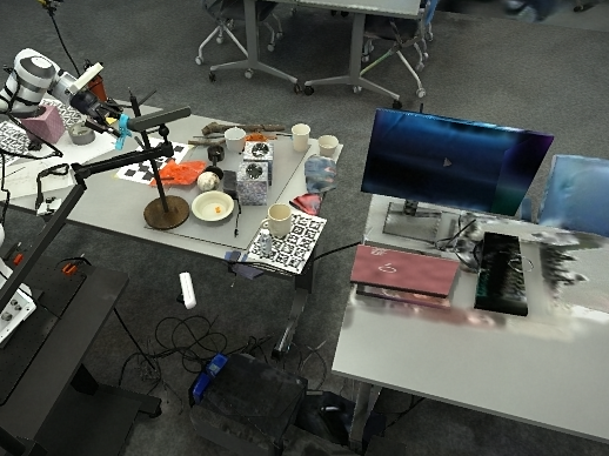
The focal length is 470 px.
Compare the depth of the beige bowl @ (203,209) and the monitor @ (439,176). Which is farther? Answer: The beige bowl is further away.
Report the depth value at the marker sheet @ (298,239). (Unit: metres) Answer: Maybe 1.74m.
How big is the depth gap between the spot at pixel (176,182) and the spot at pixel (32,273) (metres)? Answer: Approximately 0.32m.
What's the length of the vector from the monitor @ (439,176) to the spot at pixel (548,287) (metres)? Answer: Approximately 0.54m.
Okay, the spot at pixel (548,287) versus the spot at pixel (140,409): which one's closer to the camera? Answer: The nearer one is the spot at pixel (548,287).
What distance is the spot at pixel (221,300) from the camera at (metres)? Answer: Maybe 2.43m.
